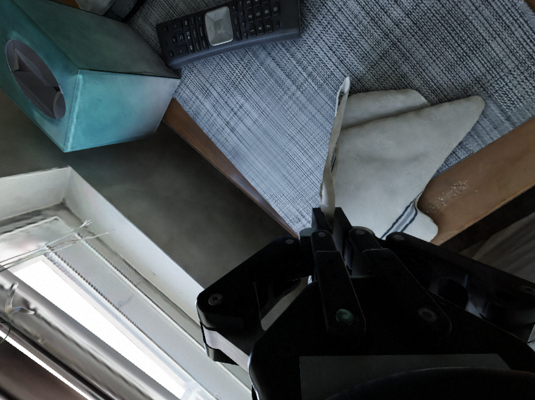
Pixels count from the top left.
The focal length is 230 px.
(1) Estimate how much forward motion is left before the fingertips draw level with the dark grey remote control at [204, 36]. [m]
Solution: 0.168
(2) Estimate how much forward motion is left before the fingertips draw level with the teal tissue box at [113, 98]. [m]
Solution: 0.135
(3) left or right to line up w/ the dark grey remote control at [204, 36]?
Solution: left
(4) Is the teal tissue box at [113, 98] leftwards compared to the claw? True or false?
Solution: true
